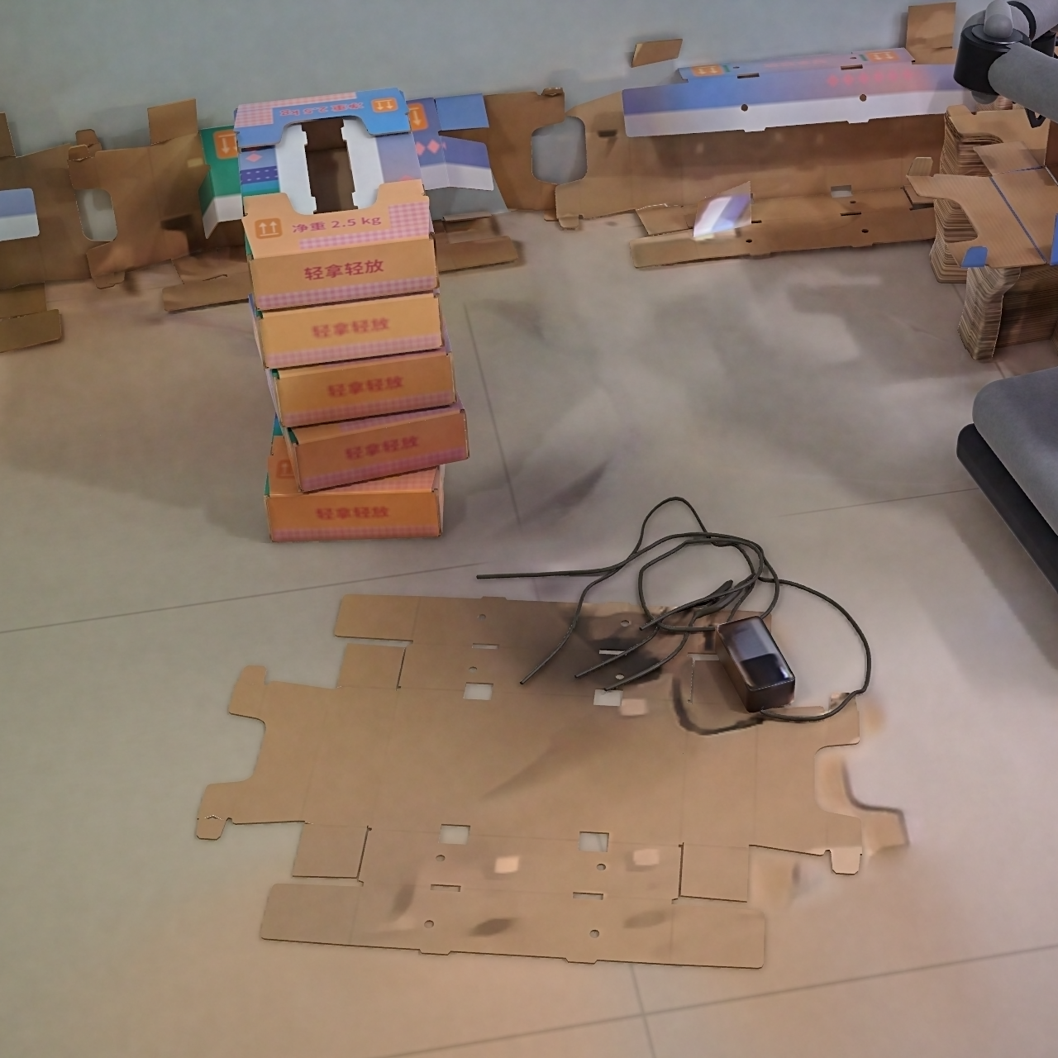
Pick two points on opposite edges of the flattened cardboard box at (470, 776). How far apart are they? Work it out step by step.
Real size ≈ 71.9 cm
Endpoints: (255, 768), (814, 791)
Size in the image = √((814 - 255)² + (791 - 768)²) = 559 px
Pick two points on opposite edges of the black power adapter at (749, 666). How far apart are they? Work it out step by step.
Real size ≈ 7.7 cm
Endpoints: (729, 677), (780, 650)
Size in the image = √((780 - 729)² + (677 - 650)²) = 58 px
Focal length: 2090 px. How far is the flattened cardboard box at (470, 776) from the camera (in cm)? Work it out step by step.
Distance = focal length · real size / size in the image = 2090 · 71.9 / 559 = 268.8 cm
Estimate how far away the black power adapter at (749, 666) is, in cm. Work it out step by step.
Distance = focal length · real size / size in the image = 2090 · 7.7 / 58 = 277.5 cm
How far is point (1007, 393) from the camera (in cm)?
292.7
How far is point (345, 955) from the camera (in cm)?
248.4
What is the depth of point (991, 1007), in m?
2.392
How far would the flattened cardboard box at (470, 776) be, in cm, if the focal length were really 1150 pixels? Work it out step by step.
Distance = focal length · real size / size in the image = 1150 · 71.9 / 559 = 147.9 cm
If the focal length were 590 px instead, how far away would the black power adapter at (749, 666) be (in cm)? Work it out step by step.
Distance = focal length · real size / size in the image = 590 · 7.7 / 58 = 78.3 cm
